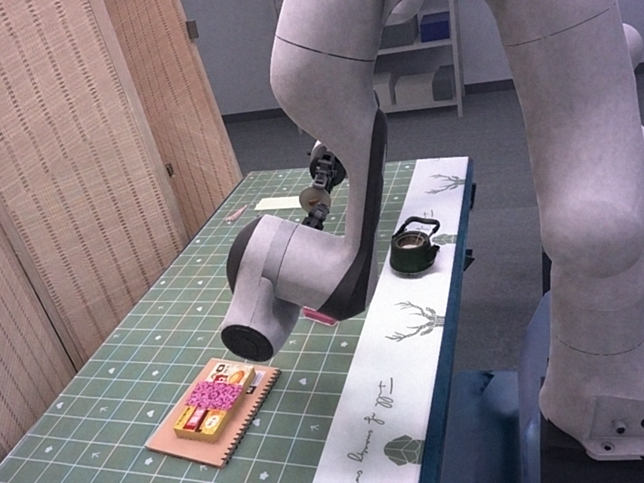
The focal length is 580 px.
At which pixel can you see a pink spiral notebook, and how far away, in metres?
(172, 447), 0.915 metres

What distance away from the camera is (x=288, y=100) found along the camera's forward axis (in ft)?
1.993

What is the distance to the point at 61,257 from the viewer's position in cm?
133.4

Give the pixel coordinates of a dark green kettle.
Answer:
(410,257)

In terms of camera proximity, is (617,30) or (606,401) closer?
(617,30)

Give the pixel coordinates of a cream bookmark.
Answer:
(267, 203)

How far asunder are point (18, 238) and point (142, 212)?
1.010ft

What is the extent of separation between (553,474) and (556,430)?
0.249 ft

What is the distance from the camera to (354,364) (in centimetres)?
101.3

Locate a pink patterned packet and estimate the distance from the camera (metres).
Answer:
(201, 394), 0.976 metres

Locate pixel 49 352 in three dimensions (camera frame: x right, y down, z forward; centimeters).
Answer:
(-61.1, 24.8, 129.6)

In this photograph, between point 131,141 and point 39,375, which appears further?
point 131,141

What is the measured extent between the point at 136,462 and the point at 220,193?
4.595 feet

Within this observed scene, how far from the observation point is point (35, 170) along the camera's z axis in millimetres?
1254

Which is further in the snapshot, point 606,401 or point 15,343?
point 15,343

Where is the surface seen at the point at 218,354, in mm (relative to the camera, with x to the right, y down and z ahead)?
(-198, 216, 1111)

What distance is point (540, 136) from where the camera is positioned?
0.607m

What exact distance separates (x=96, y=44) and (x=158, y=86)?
2.039ft

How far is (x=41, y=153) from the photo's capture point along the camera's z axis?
1256 mm

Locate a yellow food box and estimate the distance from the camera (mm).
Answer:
(219, 419), 919 mm

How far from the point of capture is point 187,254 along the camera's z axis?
1.490 metres

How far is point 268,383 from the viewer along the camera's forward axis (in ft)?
3.280
